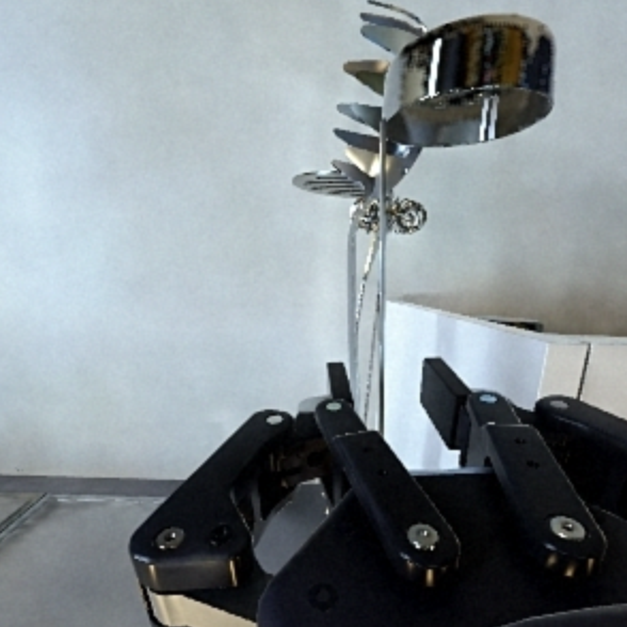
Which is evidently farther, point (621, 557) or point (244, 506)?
point (244, 506)

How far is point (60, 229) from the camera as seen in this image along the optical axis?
489 mm

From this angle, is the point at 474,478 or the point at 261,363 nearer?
the point at 474,478

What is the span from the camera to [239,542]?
0.07 meters

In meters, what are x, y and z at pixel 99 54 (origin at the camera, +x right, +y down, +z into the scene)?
(-0.236, -0.267, 0.480)

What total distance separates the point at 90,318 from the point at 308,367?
11.17 inches

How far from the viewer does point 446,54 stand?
0.435 feet

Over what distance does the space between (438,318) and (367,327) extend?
193mm

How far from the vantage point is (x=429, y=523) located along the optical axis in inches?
2.58

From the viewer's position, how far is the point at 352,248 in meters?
0.24

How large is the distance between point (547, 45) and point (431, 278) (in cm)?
38.1

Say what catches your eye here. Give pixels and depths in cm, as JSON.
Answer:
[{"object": "hanging ladle", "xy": [476, 94], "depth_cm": 17.9}, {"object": "silver pasta spoon", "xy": [363, 156], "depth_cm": 22.1}]

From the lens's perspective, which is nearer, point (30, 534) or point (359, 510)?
point (359, 510)

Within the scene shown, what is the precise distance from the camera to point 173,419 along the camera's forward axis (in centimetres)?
50.8

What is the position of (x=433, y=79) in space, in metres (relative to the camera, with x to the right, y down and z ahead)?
(0.036, -0.066, 0.135)

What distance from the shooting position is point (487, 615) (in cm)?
5.5

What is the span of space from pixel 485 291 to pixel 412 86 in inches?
16.30

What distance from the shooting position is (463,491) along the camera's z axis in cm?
8.3
